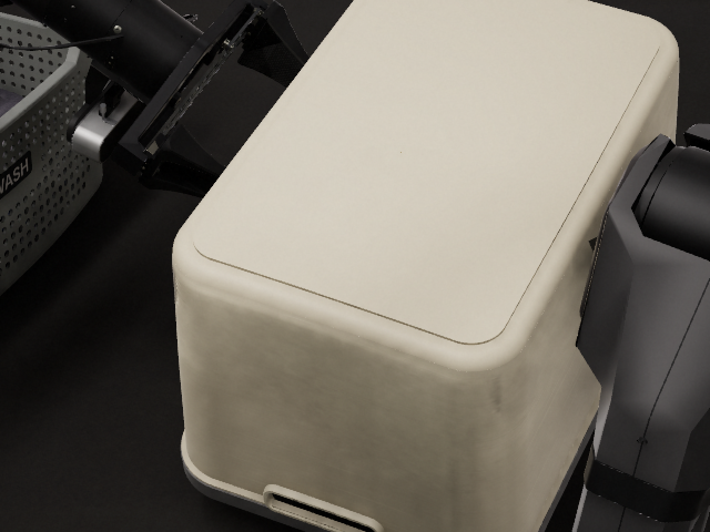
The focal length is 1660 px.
nearer of pixel (49,120) and pixel (478,426): pixel (478,426)
nearer of pixel (164,489) and pixel (271,402): pixel (271,402)
estimated depth of pixel (561,513) (metres): 1.11
